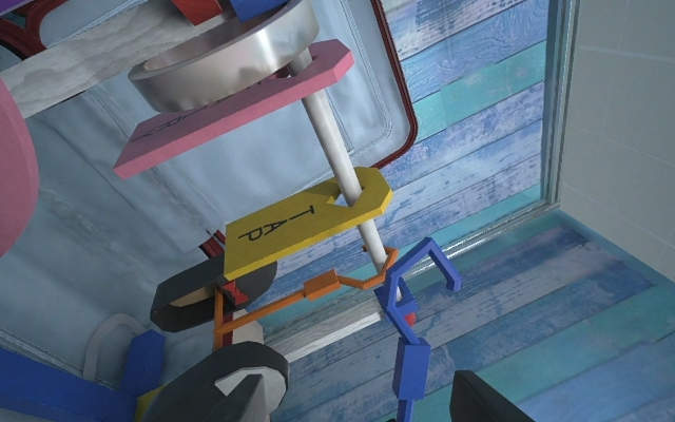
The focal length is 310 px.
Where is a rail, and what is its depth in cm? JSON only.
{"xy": [340, 159], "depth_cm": 20.2}
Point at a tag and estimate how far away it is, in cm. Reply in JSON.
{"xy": [267, 227], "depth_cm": 23.5}
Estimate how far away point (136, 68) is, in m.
0.146
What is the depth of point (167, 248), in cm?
50.6
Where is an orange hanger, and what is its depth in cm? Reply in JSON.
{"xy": [323, 287], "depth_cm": 28.1}
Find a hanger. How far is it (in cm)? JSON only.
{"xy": [419, 352], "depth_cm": 17.6}
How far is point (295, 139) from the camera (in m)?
0.534
